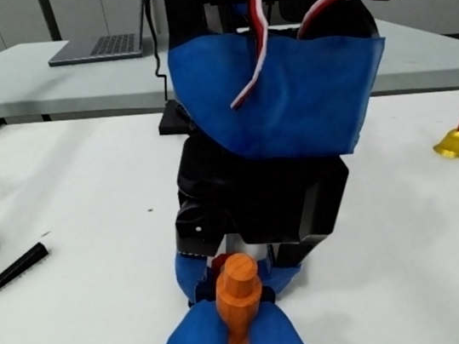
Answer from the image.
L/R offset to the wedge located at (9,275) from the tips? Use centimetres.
13.9 left

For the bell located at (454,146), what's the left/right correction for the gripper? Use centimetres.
23.9 right

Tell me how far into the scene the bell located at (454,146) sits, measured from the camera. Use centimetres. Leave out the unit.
28.7

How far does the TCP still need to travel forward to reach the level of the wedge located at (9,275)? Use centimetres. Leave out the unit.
5.8

